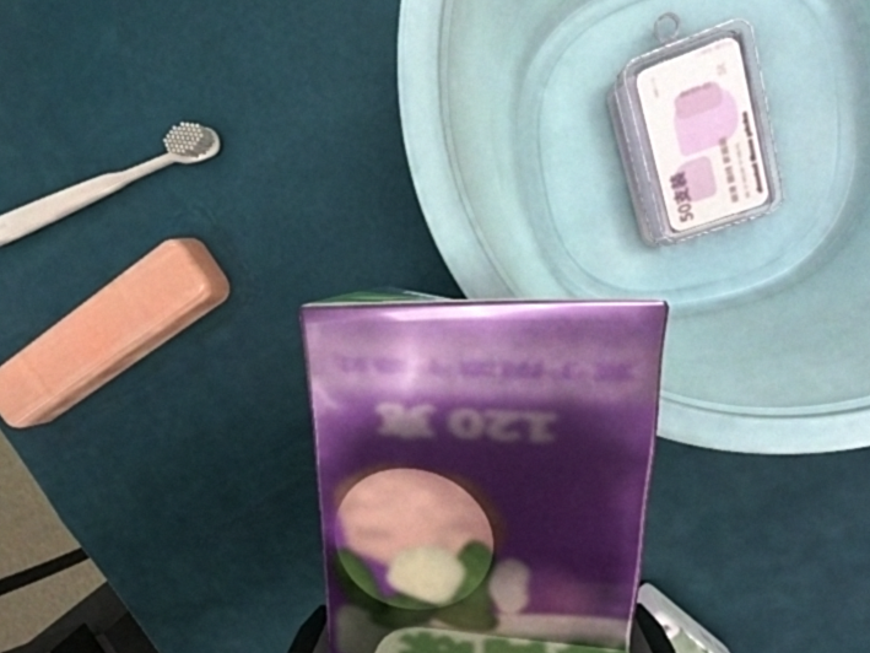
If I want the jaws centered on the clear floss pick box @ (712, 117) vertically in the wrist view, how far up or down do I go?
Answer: 15.1 cm up.
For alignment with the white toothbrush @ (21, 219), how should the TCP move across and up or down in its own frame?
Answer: 28.7 cm to the left; 11.5 cm up.
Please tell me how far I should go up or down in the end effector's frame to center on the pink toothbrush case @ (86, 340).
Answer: 3.9 cm up.
